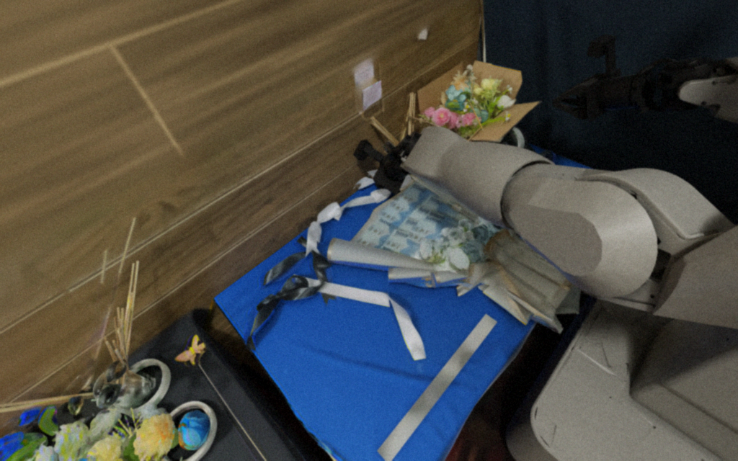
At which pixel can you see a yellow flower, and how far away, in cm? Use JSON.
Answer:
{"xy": [161, 436], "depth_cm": 49.6}

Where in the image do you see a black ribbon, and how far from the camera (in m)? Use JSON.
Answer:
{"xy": [292, 291], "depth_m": 0.697}

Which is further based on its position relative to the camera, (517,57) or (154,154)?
(517,57)

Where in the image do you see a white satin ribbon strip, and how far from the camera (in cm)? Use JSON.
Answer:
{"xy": [401, 312], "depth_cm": 65.7}

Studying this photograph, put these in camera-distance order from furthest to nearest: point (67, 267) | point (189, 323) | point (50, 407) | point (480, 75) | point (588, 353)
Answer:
1. point (480, 75)
2. point (189, 323)
3. point (588, 353)
4. point (50, 407)
5. point (67, 267)

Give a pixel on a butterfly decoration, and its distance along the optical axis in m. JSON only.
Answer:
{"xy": [181, 358], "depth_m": 0.625}

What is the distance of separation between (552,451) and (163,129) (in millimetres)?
781

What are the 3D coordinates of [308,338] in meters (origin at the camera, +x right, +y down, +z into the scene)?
(-0.119, 0.212, 0.649)

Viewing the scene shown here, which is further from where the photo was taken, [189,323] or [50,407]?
[189,323]

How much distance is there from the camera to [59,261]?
47.8 cm

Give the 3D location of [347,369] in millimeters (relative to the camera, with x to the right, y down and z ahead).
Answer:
(-39, 255, 605)

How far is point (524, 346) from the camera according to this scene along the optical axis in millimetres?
883

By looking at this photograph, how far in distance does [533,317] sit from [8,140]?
803 millimetres

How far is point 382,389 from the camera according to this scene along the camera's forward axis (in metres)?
0.579

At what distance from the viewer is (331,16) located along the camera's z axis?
59.5 cm

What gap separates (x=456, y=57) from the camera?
0.933 metres

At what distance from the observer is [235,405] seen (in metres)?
0.567

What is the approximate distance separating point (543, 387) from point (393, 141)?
620 mm

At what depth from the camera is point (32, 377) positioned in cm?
53.2

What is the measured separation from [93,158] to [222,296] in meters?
0.374

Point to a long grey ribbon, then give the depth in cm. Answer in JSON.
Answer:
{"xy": [452, 369], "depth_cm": 58.6}

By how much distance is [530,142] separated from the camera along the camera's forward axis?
3.493 feet
